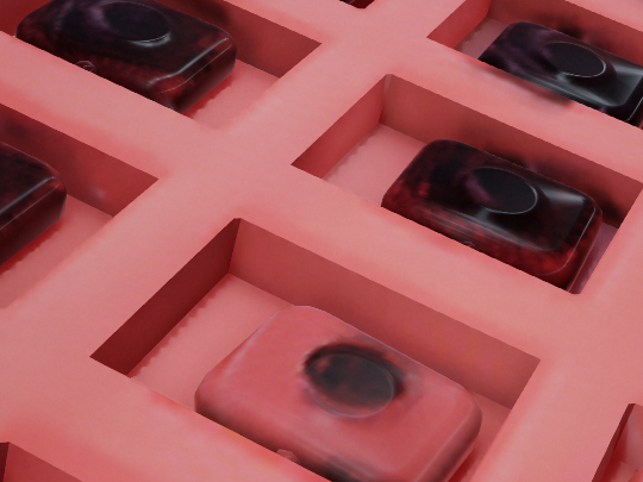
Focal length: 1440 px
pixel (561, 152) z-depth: 30.5 centimeters
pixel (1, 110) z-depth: 27.5 centimeters
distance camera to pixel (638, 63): 36.2 centimeters
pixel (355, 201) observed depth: 27.2 centimeters
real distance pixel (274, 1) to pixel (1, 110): 8.0 centimeters
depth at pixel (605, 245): 30.0 centimeters
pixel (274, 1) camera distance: 33.0 centimeters
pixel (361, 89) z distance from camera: 30.6 centimeters
